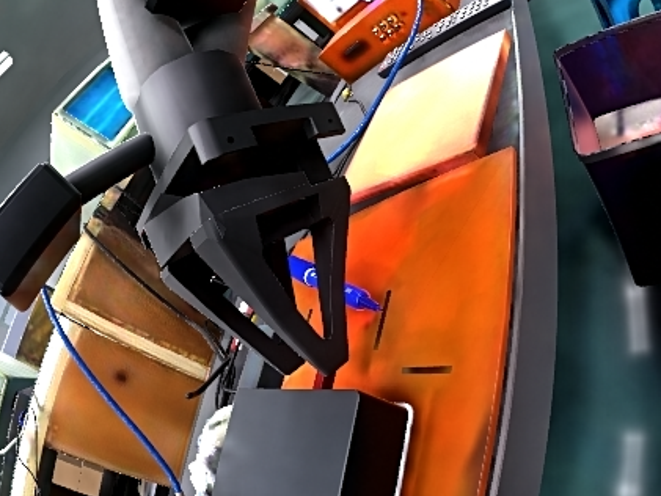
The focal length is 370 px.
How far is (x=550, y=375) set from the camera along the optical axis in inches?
5.10

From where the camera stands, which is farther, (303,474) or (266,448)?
(266,448)

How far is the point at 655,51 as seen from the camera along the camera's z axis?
546 millimetres

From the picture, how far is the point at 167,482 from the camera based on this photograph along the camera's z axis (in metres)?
0.295

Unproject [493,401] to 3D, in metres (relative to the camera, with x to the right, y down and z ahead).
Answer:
(0.053, 0.050, 0.106)

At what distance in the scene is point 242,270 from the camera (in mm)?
121

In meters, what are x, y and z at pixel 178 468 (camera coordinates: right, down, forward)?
(-0.162, 0.211, 0.307)

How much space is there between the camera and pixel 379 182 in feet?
0.795

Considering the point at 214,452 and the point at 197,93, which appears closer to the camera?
the point at 197,93

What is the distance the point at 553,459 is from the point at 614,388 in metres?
0.225

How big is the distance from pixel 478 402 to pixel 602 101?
0.994 meters

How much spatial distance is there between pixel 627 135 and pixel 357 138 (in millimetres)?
768

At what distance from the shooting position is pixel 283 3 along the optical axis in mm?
799

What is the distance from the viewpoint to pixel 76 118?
386 mm

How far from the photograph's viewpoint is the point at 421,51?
34.9 cm

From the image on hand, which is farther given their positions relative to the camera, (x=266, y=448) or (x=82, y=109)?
(x=82, y=109)

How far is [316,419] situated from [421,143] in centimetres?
17.6
